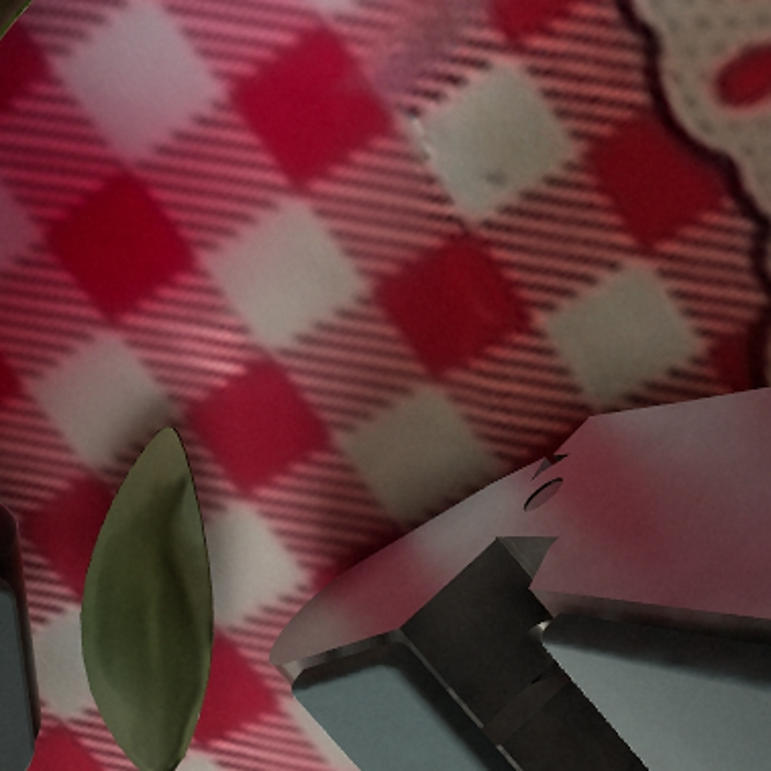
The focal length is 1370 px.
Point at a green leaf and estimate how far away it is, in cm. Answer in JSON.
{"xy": [139, 590], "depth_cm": 13.6}
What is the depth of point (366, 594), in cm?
12.5
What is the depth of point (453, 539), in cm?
12.0
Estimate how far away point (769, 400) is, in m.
0.093
